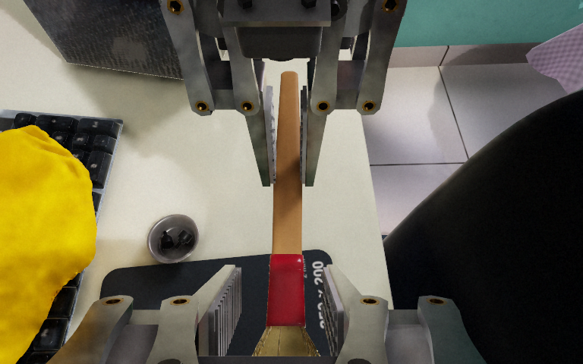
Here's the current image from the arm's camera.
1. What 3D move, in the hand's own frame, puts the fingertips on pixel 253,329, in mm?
Go 25mm left, 68mm down and 112mm forward.
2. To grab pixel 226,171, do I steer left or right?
left
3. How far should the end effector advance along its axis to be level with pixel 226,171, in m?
0.189m forward.
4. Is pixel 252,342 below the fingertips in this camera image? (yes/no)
Yes.
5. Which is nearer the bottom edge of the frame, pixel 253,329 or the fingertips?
Pixel 253,329 is nearer the bottom of the frame than the fingertips.
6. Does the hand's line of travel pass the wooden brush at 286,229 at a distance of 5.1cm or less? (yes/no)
Yes
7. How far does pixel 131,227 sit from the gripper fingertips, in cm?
Around 21.3cm to pixel 131,227.
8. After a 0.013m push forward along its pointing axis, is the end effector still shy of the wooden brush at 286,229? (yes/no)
Yes
